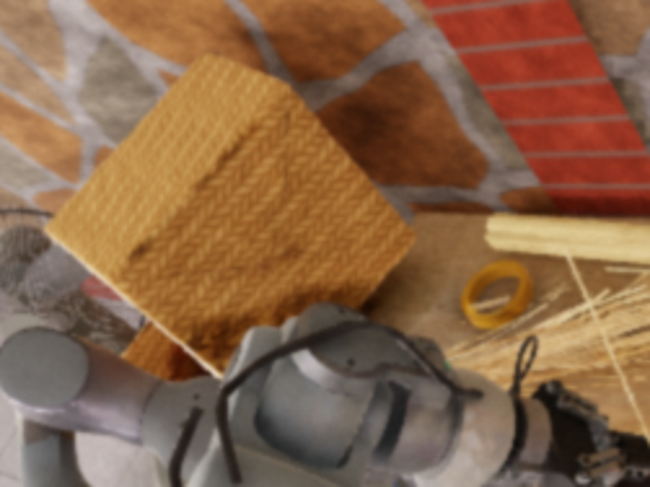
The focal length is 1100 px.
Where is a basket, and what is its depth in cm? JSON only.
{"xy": [229, 211], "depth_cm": 136.6}
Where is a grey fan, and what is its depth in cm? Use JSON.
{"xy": [24, 273], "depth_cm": 194.5}
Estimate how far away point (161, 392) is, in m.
1.08
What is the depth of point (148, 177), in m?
1.40
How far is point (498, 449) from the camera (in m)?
0.70
